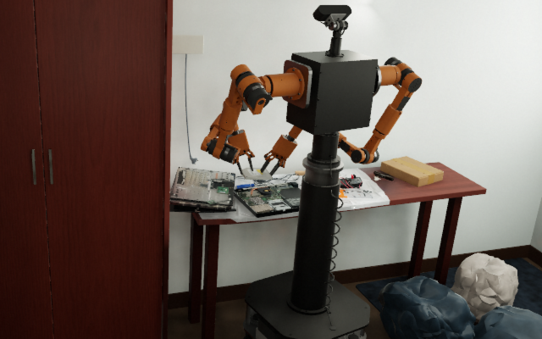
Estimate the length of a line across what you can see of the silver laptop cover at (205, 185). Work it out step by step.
Real size ~ 27.3 cm
Edge pixels: (173, 182), (234, 189)
Size in pixels = sqrt((234 - 173)**2 + (189 - 182)**2) = 61 px
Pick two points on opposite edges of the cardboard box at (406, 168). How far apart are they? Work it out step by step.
Real size ~ 28.4 cm
Edge pixels: (386, 160), (436, 181)
Size in pixels = sqrt((436 - 386)**2 + (181 - 160)**2) = 54 px
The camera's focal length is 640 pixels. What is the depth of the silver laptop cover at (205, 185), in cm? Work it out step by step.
Distance from the camera = focal length * real size / size in pixels = 640 * 27.3 / 61 = 286.4 cm
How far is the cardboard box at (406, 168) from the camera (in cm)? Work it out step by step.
Distance from the camera = focal length * real size / size in pixels = 640 * 28.4 / 54 = 336.6 cm
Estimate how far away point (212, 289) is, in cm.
296.7
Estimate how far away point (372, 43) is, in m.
3.242
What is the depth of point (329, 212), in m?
2.576
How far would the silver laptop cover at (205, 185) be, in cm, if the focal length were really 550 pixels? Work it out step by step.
Distance from the camera = focal length * real size / size in pixels = 550 * 27.3 / 61 = 246.1 cm
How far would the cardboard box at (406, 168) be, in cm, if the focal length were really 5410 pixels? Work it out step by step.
Distance from the camera = focal length * real size / size in pixels = 5410 * 28.4 / 54 = 2845.3 cm
